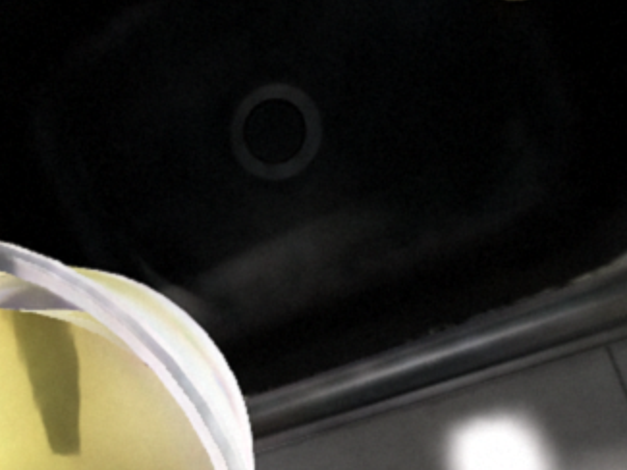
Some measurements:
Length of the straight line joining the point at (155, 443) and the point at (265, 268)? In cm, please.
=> 32.4 cm
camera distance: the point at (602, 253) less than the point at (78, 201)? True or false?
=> true
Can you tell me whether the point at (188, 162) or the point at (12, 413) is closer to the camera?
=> the point at (12, 413)
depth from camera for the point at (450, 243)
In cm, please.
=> 39.2 cm
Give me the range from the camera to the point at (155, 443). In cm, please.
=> 8.8 cm
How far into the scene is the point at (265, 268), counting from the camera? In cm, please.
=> 41.1 cm
